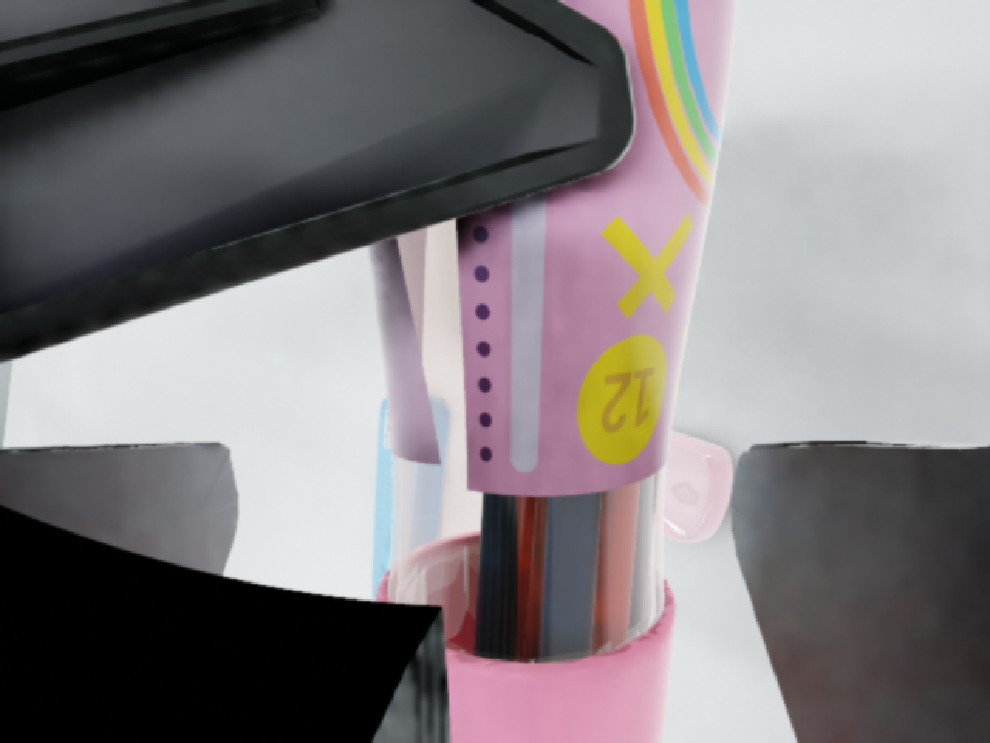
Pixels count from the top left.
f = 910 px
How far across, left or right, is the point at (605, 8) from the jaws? 0.013m right
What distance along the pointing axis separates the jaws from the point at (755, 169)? 0.146m
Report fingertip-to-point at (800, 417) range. 0.149m
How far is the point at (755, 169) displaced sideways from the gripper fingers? 0.075m right
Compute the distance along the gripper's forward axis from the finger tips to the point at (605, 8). 0.005m
